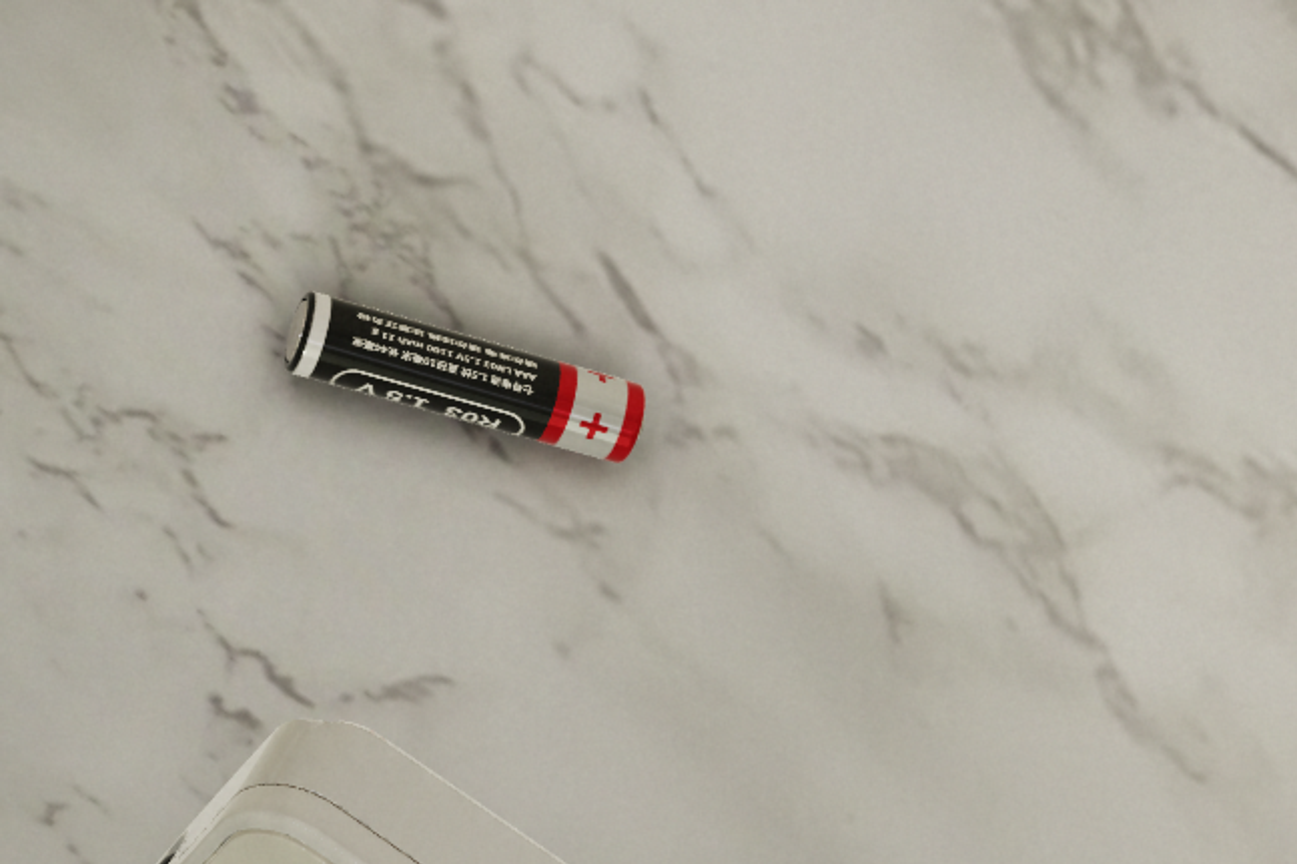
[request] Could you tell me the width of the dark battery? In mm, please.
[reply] 10 mm
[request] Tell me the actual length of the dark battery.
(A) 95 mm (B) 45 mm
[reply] (B) 45 mm
